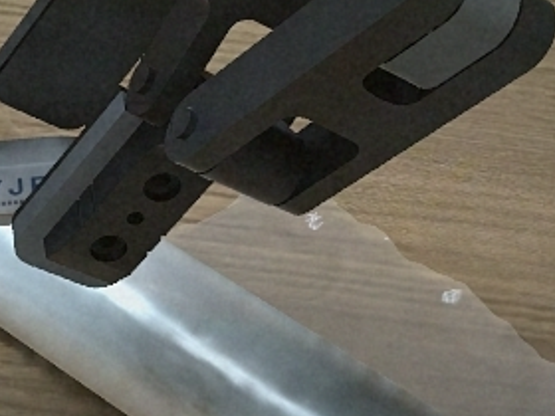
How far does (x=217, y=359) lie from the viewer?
1.358ft

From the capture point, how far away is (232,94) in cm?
25.1

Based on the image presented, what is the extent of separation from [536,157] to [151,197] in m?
0.283

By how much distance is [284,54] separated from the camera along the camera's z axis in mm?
244

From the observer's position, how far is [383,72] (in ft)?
0.807

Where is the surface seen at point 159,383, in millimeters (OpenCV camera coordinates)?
(-29, 43, 419)

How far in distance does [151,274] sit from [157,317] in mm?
13

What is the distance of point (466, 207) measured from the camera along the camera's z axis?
52.7cm

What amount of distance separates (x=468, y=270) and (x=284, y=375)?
11.3cm

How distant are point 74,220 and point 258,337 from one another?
13.5 cm

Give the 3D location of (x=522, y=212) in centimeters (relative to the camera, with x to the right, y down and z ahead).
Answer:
(7.6, 0.2, 52.7)

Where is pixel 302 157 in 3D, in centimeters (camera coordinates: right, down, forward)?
(0.4, -0.8, 26.4)

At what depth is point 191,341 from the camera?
41.8 centimetres

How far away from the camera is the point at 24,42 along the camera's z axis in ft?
1.056

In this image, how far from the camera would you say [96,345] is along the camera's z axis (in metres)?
0.429

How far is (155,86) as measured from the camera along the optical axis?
271 mm
